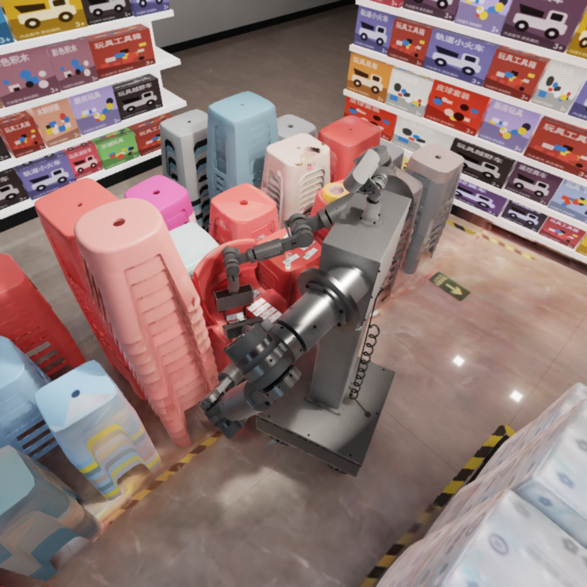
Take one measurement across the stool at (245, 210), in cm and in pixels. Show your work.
Real span ≈ 37.2 cm
Edge pixels: (209, 215), (276, 207)
Apparent span = sqrt((276 - 209)^2 + (215 - 207)^2) = 67 px
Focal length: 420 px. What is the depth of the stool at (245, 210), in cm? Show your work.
Depth = focal length * real span / apparent span = 420 * 37.2 / 67 = 233.2 cm
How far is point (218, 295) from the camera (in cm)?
179.1
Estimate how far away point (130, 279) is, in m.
1.366
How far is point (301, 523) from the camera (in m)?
2.051
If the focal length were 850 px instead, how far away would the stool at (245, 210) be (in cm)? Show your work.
Depth = focal length * real span / apparent span = 850 * 37.2 / 67 = 471.9 cm
